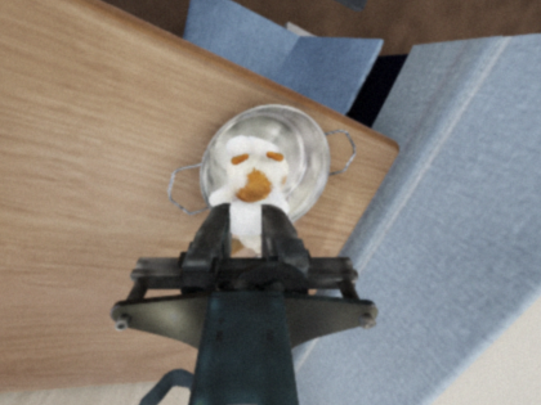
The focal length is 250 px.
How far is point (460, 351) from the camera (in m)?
0.177
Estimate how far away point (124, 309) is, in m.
0.092
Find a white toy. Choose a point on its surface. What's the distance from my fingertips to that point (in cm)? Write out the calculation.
Where the fingertips would meet: at (246, 220), depth ≈ 15.1 cm
White toy: at (247, 181), depth ≈ 13.1 cm
Forward = object depth - fingertip depth = 13.1 - 15.1 = -2.0 cm
Right of the fingertips ≈ 0.1 cm
Down from the fingertips ≈ -2.3 cm
Total distance = √(forward² + right² + down²) = √((-2.0)² + 0.1² + (-2.3)²) = 3.0 cm
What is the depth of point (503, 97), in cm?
18.2
